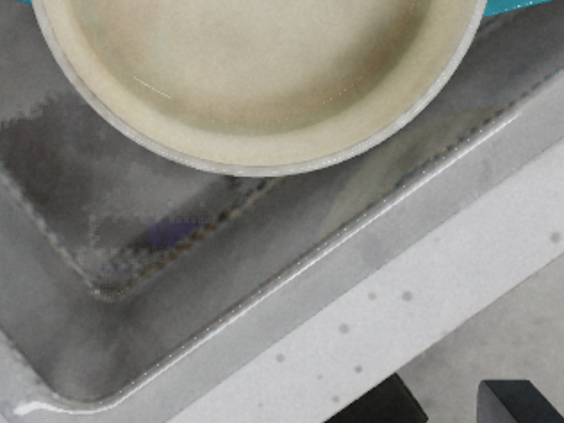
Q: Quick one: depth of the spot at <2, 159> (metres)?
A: around 0.366m
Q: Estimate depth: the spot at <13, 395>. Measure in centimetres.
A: around 30.8cm
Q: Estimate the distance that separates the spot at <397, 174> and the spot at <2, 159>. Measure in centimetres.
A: around 13.1cm
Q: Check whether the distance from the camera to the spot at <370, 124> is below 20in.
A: yes
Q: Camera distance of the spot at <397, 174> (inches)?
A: around 12.4in
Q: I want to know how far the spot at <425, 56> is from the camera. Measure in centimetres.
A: around 33.6cm
